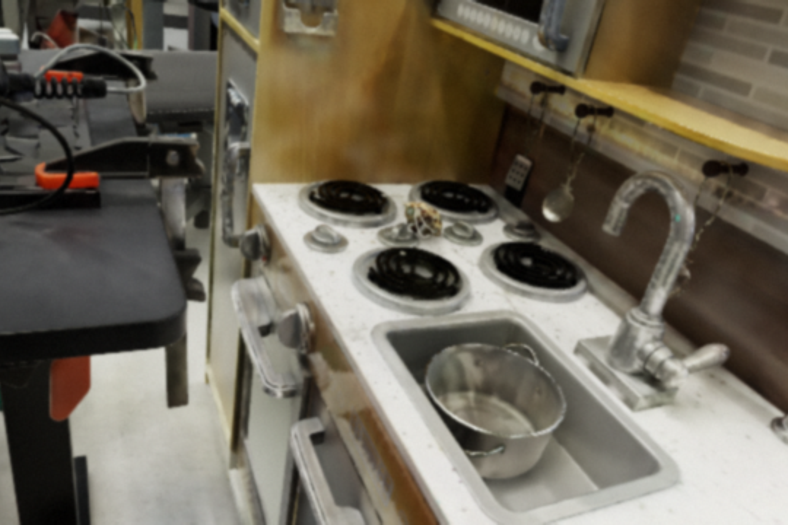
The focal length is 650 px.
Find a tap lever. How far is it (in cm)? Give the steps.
Pixel: (654, 365)
Opposite edges: (645, 368), (722, 364)
Size in pixels = sqrt((722 - 645)**2 + (368 - 364)**2) = 77 px
Physical size ~ 7.0 cm
Depth = focal length * physical size / size in pixels = 650 * 7.0 / 77 = 59.1 cm
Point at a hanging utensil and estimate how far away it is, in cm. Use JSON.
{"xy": [547, 201], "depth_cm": 82.6}
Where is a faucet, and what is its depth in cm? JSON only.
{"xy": [661, 285], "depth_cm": 57.1}
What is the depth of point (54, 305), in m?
0.346
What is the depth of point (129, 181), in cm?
49.8
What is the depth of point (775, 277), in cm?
62.2
